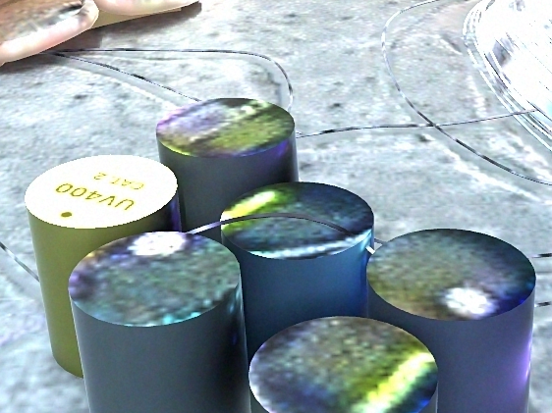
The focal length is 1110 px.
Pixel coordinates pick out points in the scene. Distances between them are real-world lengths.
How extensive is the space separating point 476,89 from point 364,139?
0.055 m

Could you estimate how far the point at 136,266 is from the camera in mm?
217

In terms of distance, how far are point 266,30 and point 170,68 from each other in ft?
0.162

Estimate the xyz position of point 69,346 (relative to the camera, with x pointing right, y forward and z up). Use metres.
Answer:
(-0.046, 0.248, -0.031)

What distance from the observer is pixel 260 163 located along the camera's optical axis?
25.2cm

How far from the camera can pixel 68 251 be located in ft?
0.765

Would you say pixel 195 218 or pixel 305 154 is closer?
pixel 195 218

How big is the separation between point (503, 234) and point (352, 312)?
0.261 ft

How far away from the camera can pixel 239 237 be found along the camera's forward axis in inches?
9.14

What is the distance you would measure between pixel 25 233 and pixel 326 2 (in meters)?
0.203

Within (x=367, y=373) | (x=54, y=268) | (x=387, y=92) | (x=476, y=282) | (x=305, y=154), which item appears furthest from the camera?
(x=387, y=92)

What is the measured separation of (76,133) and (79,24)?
2.70 inches

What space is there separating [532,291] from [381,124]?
0.156m

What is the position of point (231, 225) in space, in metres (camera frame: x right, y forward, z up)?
(-0.010, 0.237, -0.004)

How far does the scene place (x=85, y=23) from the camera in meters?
0.416

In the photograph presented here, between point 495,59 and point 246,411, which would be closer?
point 246,411

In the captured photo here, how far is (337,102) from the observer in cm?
37.7

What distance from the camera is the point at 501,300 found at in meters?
0.209

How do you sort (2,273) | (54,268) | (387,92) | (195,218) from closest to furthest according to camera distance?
(54,268)
(195,218)
(2,273)
(387,92)

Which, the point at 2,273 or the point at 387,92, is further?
the point at 387,92

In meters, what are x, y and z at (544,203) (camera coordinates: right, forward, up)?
(0.076, 0.313, 0.001)

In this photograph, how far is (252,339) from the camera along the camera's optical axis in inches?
9.37

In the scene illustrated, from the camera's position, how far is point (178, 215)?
245mm
